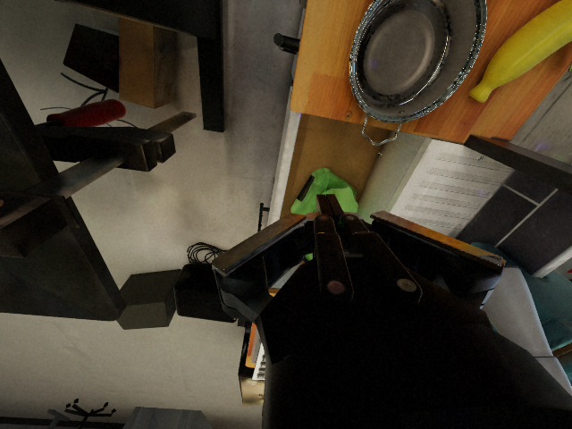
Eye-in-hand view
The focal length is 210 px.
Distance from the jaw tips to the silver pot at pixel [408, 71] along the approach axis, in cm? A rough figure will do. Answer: 8 centimetres
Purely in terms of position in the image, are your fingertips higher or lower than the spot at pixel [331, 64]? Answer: lower
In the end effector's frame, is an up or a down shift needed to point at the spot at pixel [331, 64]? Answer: up
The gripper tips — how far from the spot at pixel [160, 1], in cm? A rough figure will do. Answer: 42 centimetres
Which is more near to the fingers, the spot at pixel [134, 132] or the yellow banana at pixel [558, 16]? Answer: the spot at pixel [134, 132]
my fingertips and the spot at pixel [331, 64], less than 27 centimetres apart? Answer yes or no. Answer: yes
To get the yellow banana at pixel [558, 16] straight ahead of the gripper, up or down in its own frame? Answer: up
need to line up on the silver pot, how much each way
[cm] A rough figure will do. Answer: right: 8 centimetres and up: 10 centimetres
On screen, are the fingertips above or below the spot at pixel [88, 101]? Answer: below
